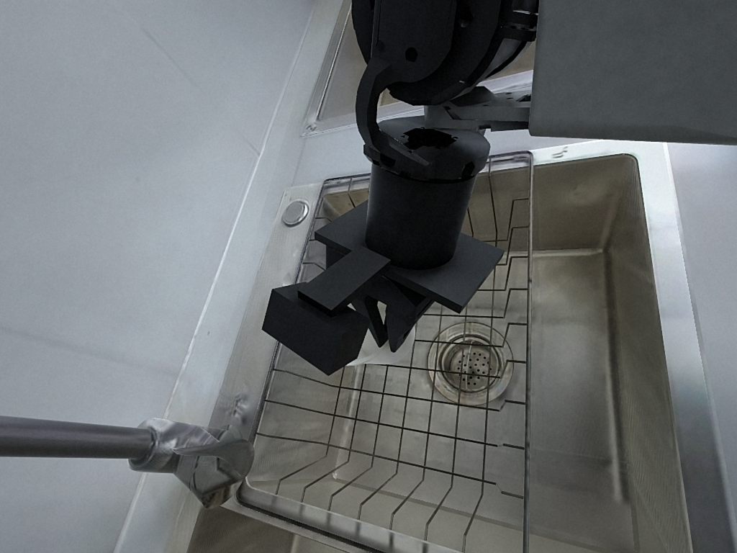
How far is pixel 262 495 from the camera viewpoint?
33.8cm

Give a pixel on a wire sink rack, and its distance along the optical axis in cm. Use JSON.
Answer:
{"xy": [528, 388], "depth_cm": 28.2}

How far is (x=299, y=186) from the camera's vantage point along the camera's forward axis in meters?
0.506

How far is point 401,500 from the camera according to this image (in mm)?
435

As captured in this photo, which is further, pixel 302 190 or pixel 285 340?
pixel 302 190

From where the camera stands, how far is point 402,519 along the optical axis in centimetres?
33.0

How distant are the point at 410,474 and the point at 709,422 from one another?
31.3 centimetres

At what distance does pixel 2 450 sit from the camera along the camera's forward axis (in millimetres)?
217

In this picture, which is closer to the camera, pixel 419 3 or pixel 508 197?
pixel 419 3

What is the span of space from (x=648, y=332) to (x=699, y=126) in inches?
10.27

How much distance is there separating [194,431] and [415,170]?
0.307 meters

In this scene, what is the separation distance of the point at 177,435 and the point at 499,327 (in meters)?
0.385

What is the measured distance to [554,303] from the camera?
471 mm

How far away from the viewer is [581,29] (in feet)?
0.350

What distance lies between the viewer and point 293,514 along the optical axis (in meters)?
0.319

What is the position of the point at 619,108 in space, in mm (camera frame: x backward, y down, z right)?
(-109, -50, 74)

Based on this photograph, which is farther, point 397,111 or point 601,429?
point 397,111

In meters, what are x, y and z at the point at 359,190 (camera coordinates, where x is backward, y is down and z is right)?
(-0.458, -0.107, -0.011)
